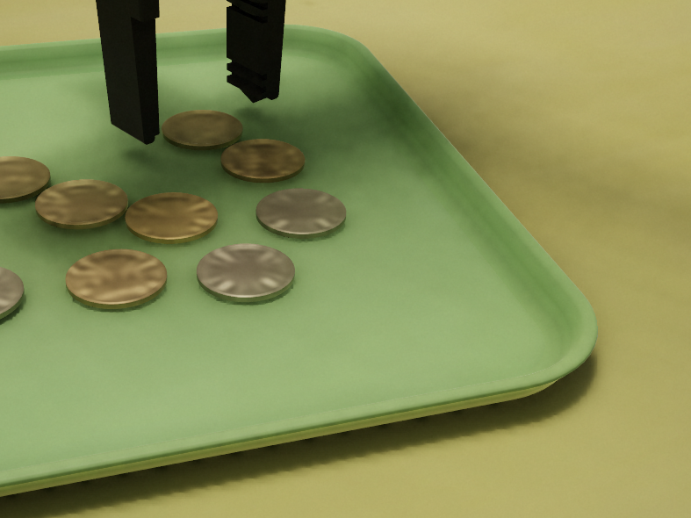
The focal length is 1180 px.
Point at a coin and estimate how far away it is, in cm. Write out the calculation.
Location: (201, 130)
Edges: (161, 129), (242, 129)
Size in pixels = 242 - 161 = 81 px
True size ≈ 2.4 cm
Depth = focal length * true size / size in pixels = 1180 * 2.4 / 81 = 35.0 cm
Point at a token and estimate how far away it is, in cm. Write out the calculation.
Location: (174, 217)
Edges: (124, 218), (217, 218)
Size in pixels = 217 - 124 = 93 px
True size ≈ 2.4 cm
Depth = focal length * true size / size in pixels = 1180 * 2.4 / 93 = 30.5 cm
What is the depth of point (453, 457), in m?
0.24
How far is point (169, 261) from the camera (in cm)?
29.5
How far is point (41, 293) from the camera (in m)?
0.28
